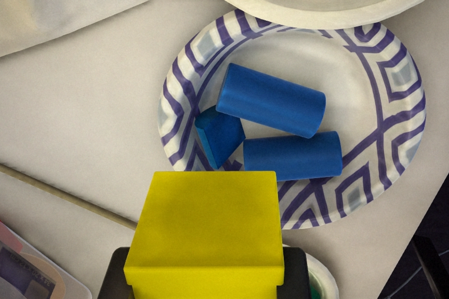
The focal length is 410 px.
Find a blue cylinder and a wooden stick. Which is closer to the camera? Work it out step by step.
Blue cylinder: at (281, 99), depth: about 22.9 cm
Wooden stick: at (8, 171), depth: about 28.8 cm
Comparison: 22.9 < 28.8
Closer to the camera: blue cylinder
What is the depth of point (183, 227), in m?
0.08
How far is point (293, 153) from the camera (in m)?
0.25
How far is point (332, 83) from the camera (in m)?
0.25
